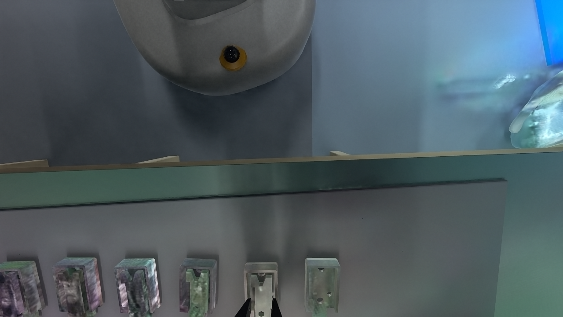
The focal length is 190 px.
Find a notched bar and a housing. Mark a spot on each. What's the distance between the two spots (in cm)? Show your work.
Notched bar: pixel (203, 282), depth ≈ 10.5 cm
Housing: pixel (332, 271), depth ≈ 11.0 cm
Difference in the image plane ≈ 7.3 cm
Depth difference = 11.0 - 10.5 = 0.5 cm
Total distance = √(difference in the image plane² + depth difference²) = √(7.3² + 0.5²) = 7.3 cm
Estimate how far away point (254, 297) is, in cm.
11.2
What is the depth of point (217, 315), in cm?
11.7
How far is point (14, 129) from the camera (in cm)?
79.6
